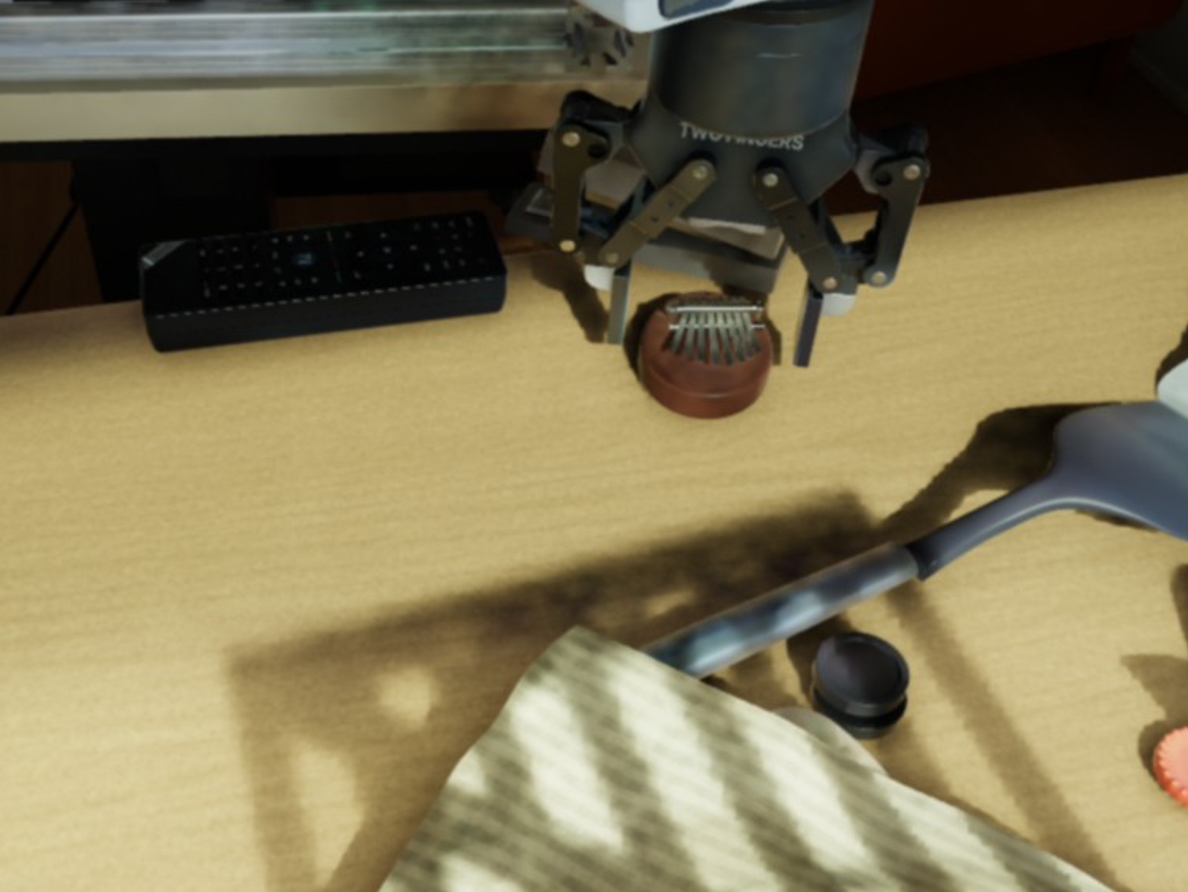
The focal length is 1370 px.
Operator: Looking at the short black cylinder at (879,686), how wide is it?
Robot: ~0.032 m.
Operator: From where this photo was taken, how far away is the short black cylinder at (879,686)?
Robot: ~0.467 m.
